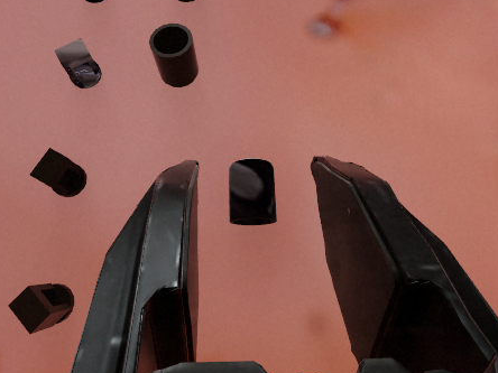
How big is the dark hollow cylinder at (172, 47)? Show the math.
Real size ≈ 2.2 cm
Opposite edges: (167, 24), (182, 87)
Size in pixels = √((182 − 167)² + (87 − 24)²) = 65 px
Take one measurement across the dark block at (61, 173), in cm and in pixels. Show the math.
Real size ≈ 1.0 cm
Opposite edges: (51, 189), (71, 160)
Size in pixels = √((71 − 51)² + (189 − 160)²) = 35 px
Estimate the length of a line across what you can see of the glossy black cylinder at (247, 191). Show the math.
Real size ≈ 1.4 cm
Opposite edges: (229, 191), (274, 191)
Size in pixels = 274 − 229 = 45 px
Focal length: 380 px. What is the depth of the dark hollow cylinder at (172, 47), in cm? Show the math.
Depth = focal length × real size ÷ size in pixels = 380 × 2.2 ÷ 65 = 12.9 cm
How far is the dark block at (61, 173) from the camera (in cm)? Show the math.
Depth = focal length × real size ÷ size in pixels = 380 × 1.0 ÷ 35 = 10.9 cm
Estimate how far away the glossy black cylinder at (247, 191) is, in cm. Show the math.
Depth = focal length × real size ÷ size in pixels = 380 × 1.4 ÷ 45 = 11.8 cm
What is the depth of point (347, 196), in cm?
7.8
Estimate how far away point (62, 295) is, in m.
0.115
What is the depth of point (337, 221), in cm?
8.5
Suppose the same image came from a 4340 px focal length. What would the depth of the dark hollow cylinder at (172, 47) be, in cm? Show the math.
Depth = focal length × real size ÷ size in pixels = 4340 × 2.2 ÷ 65 = 146.9 cm
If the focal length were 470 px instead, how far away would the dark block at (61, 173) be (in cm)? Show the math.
Depth = focal length × real size ÷ size in pixels = 470 × 1.0 ÷ 35 = 13.4 cm
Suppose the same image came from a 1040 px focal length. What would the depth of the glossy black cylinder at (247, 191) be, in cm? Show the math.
Depth = focal length × real size ÷ size in pixels = 1040 × 1.4 ÷ 45 = 32.4 cm
